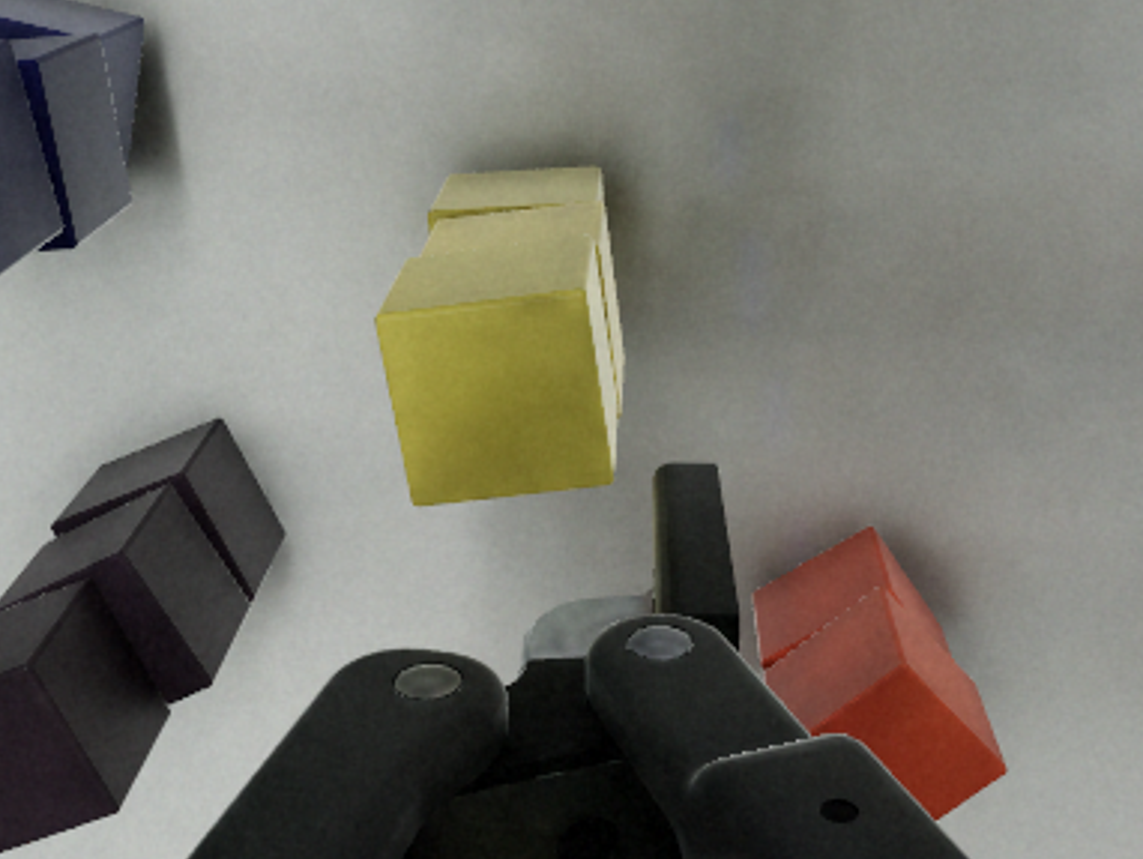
Jaw opening for the yellow cube at pixel (474, 321), in cm? Digits only. -> 2.8
How much distance separates the camera from the yellow block at pixel (584, 187), in cm? Digits only. -> 23.7
what is distance between the dark purple cube at pixel (169, 627) and the red block at pixel (776, 621)
(Unit: cm) Digits only. -> 10.2
